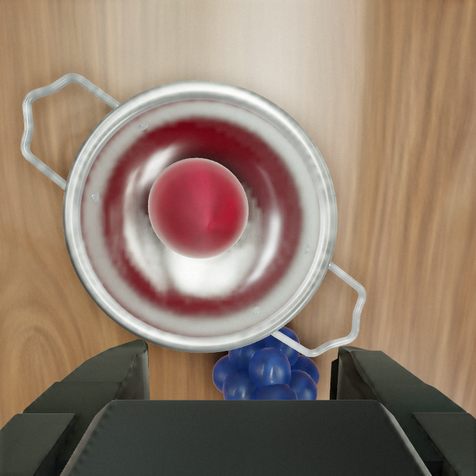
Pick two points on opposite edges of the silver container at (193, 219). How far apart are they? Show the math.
Physical size ≈ 9.9 cm
Edges: (187, 352), (200, 80)
Size in pixels = √((200 - 187)² + (352 - 80)²) = 272 px
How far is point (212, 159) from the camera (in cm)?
14.6
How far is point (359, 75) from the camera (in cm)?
14.4
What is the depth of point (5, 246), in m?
0.15
